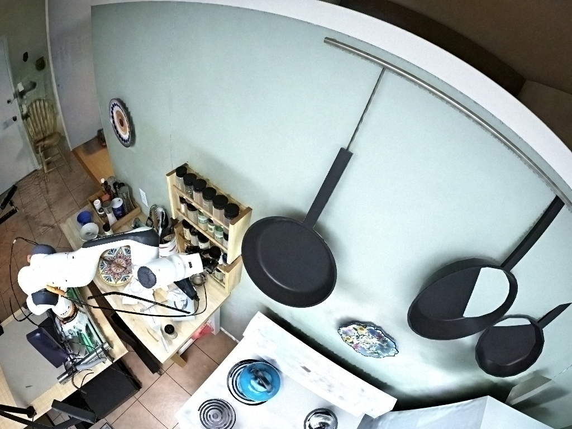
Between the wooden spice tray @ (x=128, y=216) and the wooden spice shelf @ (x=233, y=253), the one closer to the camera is the wooden spice shelf.
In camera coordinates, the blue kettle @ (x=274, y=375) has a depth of ninety-eight centimetres.
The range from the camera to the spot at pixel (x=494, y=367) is forty-seven centimetres.
